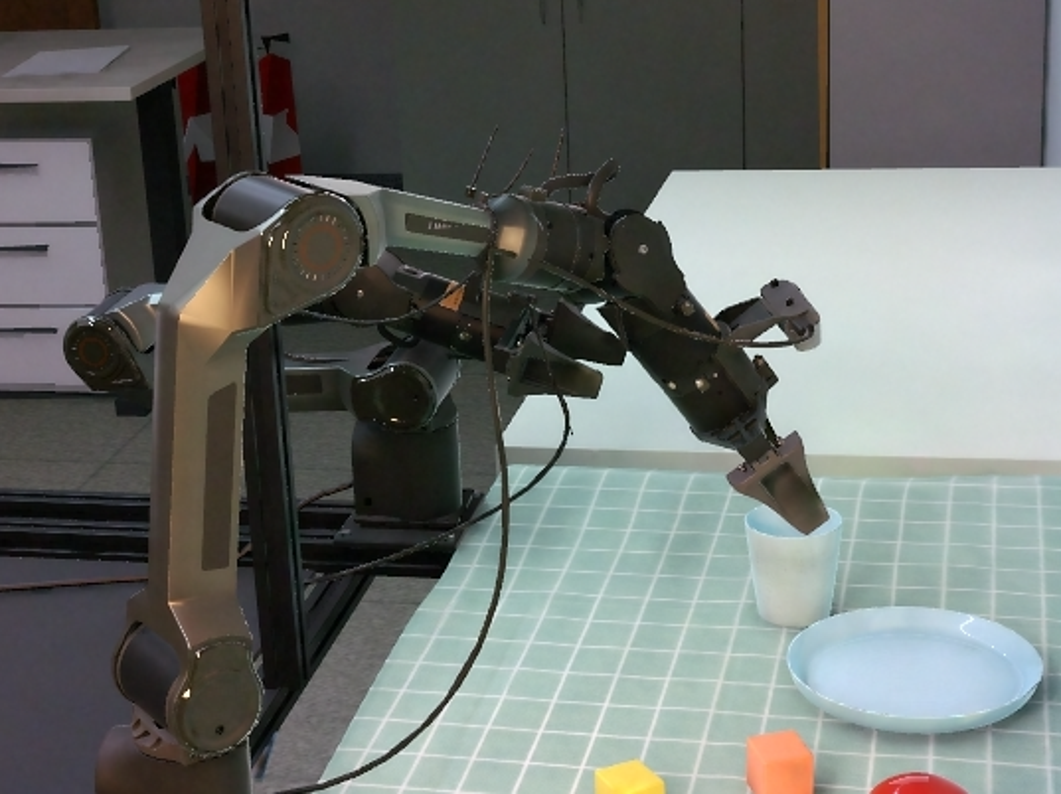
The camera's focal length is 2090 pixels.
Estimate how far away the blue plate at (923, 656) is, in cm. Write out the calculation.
True size ≈ 18.1 cm
Edge pixels: (788, 669), (1043, 669)
Size in the image = 1043 - 788 = 255 px
Distance from the camera = focal length · true size / size in the image = 2090 · 18.1 / 255 = 148.3 cm
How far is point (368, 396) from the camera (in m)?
1.813
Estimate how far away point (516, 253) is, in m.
1.323
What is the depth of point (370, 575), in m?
1.863
